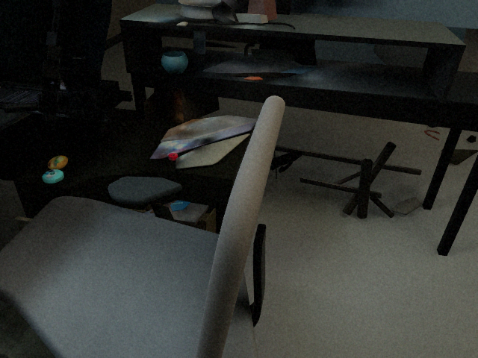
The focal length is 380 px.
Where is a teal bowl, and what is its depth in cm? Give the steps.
Pixel: (171, 58)
Endpoints: (161, 62), (188, 62)
Apparent size = 188 - 161 = 27 px
Actual size ≈ 10.8 cm
Depth = focal length · actual size / apparent size = 380 · 10.8 / 27 = 152.0 cm
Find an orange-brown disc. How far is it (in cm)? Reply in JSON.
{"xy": [60, 162], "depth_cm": 135.5}
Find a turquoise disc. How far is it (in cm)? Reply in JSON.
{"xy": [57, 175], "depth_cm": 131.2}
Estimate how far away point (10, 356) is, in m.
1.073
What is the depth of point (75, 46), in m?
1.150
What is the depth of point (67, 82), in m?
1.198
